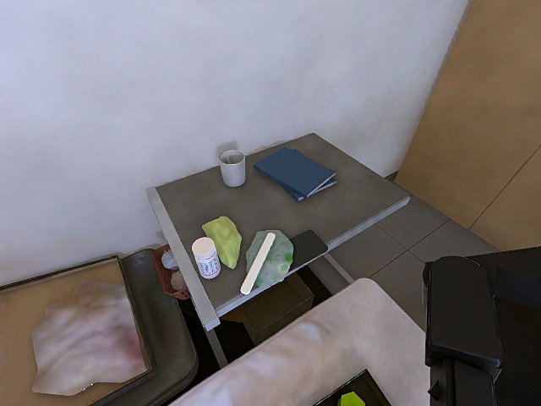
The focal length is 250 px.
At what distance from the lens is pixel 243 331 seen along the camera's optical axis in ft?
3.352

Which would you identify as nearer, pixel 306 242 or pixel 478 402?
pixel 478 402

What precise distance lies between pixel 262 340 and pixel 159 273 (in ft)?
1.627

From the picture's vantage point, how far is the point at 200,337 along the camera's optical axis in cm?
100.6

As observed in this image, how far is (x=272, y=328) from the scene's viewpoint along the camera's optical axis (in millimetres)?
938

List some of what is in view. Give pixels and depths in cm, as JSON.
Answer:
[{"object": "mug", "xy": [236, 172], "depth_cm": 72.1}, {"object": "book", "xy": [313, 172], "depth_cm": 76.3}, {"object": "crumpled green wrapper", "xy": [226, 229], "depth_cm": 59.3}, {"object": "pale green bag", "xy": [280, 259], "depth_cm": 55.6}, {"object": "white tub", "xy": [212, 268], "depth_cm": 51.8}, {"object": "phone", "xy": [307, 242], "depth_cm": 60.2}]

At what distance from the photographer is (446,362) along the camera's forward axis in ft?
1.172

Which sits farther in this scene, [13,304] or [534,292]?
[13,304]

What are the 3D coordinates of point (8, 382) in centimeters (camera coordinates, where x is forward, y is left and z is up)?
(54.9, 57.5, -39.5)

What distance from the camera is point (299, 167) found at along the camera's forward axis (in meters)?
0.784

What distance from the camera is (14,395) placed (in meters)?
0.534

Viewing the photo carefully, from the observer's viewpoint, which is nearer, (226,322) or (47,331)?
(47,331)

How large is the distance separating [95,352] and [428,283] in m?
0.735

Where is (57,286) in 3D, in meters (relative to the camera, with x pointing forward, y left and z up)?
(0.730, 0.624, -0.243)

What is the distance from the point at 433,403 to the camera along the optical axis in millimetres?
361

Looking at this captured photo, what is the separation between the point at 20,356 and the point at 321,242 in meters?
0.760

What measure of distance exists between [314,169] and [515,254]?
1.599 ft

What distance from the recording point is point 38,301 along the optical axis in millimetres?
690
